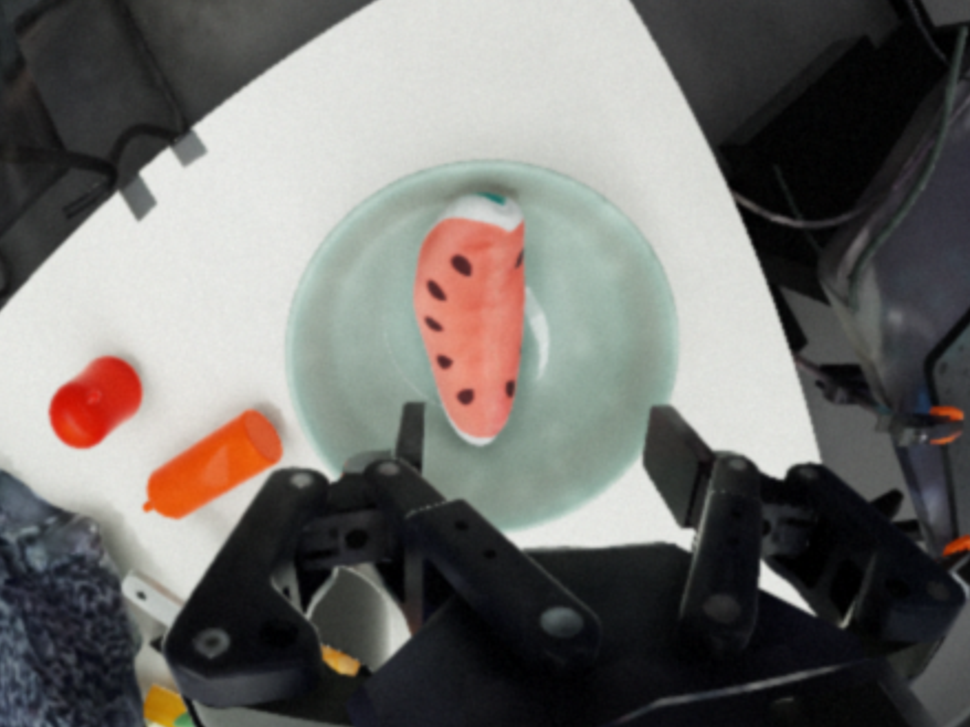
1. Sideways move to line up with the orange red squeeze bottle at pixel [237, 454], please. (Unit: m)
Approximately 0.146 m to the left.
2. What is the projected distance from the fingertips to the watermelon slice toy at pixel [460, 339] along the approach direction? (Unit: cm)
It's 8.8 cm.
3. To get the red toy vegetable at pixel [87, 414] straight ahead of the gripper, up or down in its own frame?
Go down.
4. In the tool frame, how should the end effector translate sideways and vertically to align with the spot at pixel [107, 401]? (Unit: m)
It's 0.222 m to the left and 0.041 m down in the gripper's frame.
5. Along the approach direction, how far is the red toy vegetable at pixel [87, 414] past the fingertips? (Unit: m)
Something like 0.084 m.
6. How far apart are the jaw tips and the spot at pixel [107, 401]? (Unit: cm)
Something like 24.7 cm.
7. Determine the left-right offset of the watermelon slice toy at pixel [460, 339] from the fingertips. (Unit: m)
Close to 0.021 m to the left.
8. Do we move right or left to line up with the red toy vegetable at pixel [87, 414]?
My answer: left.
